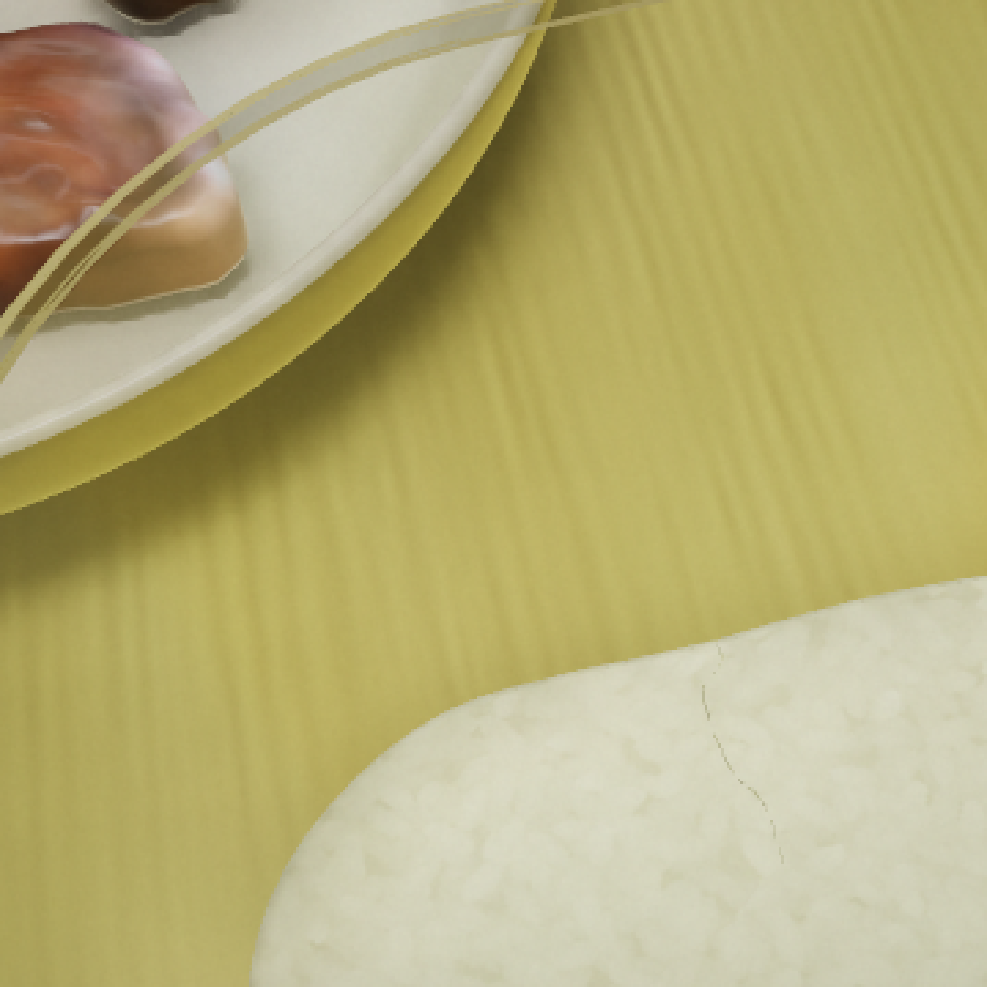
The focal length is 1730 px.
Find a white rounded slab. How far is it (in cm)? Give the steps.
Location: (552, 807)
Opposite edges: (263, 916), (753, 794)
Span in the image = √((753 - 263)² + (916 - 794)²) = 505 px
Physical span ≈ 4.6 cm
Distance = focal length · physical span / span in the image = 1730 · 4.6 / 505 = 15.8 cm
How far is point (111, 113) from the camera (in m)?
0.219
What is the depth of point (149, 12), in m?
0.240
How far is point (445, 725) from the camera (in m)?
0.170
